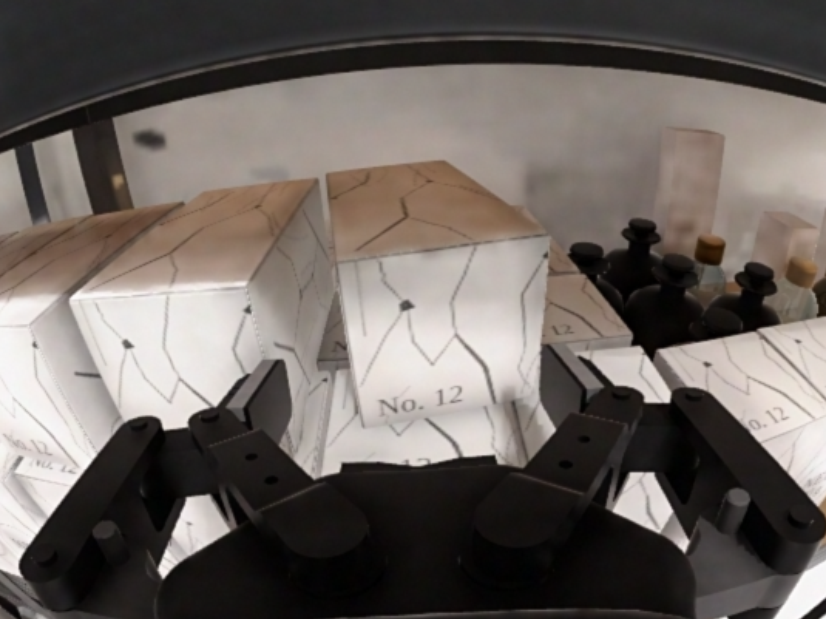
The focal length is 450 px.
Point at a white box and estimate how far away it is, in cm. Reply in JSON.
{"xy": [453, 301], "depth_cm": 15.8}
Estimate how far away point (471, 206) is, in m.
0.187
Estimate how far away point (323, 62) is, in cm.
42.0
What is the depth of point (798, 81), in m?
0.403
